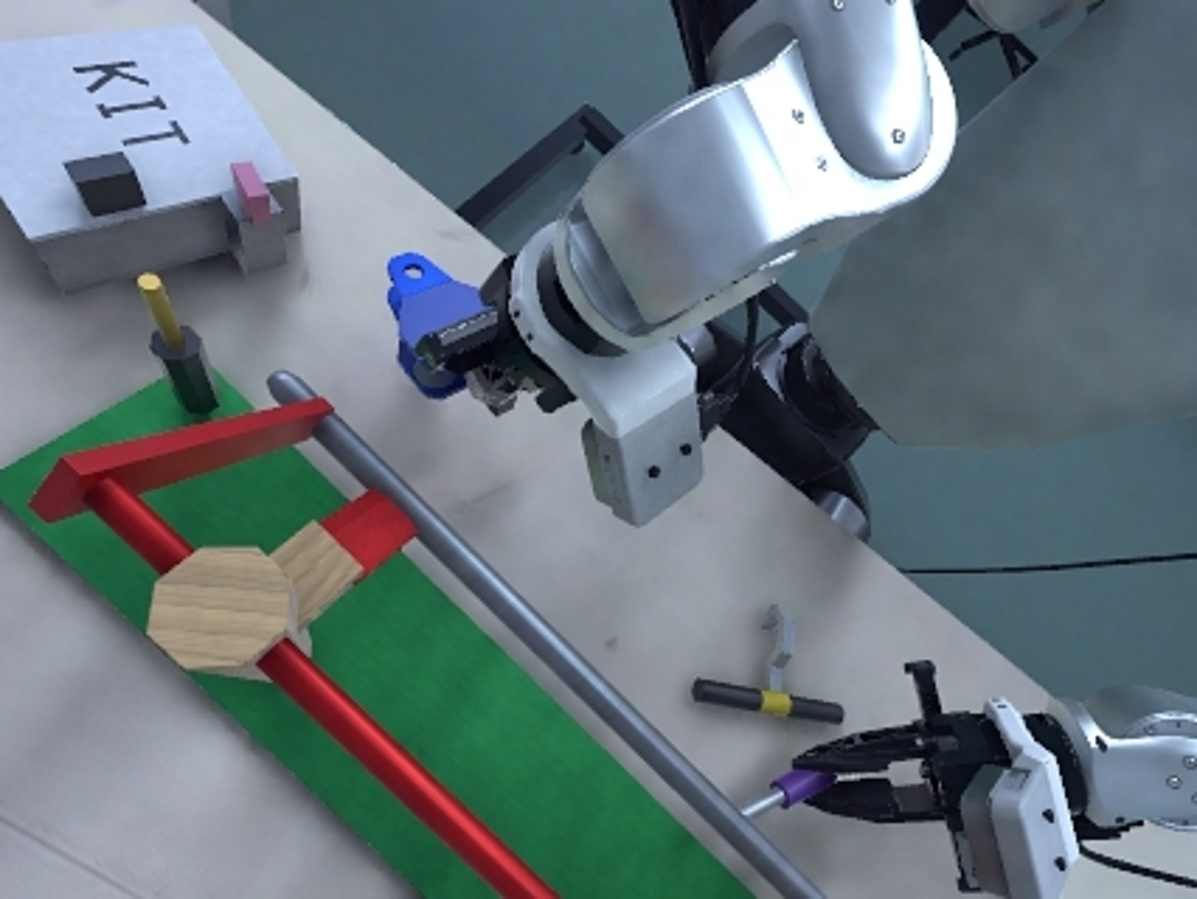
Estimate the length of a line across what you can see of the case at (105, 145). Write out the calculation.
Actual span ≈ 13.0 cm
Endpoints: (95, 34), (119, 280)
Apparent span = √((119 - 95)² + (280 - 34)²) = 247 px
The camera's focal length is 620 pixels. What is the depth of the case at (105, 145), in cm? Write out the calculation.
Depth = focal length × actual span / apparent span = 620 × 13.0 / 247 = 32.6 cm
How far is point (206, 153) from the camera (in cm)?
33.1
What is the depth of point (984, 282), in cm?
34.1
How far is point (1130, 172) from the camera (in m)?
0.273
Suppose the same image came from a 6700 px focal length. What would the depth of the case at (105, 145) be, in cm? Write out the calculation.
Depth = focal length × actual span / apparent span = 6700 × 13.0 / 247 = 352.6 cm
